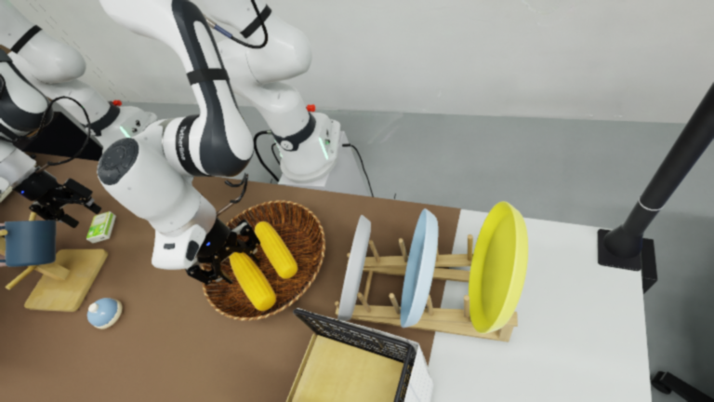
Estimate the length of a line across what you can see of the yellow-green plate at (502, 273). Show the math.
Actual size: about 18.2 cm
Edges: (488, 333), (509, 203)
Apparent size = sqrt((509 - 488)^2 + (333 - 203)^2) = 132 px
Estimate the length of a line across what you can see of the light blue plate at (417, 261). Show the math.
Actual size: about 16.7 cm
Edges: (408, 326), (431, 213)
Apparent size = sqrt((431 - 408)^2 + (326 - 213)^2) = 115 px
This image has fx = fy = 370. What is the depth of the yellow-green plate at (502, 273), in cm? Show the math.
Depth = focal length * actual size / apparent size = 370 * 18.2 / 132 = 51.0 cm
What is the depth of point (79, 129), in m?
1.913
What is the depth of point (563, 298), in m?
0.631
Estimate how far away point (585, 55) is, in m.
1.516
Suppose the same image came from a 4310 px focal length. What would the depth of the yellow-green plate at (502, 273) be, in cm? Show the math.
Depth = focal length * actual size / apparent size = 4310 * 18.2 / 132 = 594.3 cm
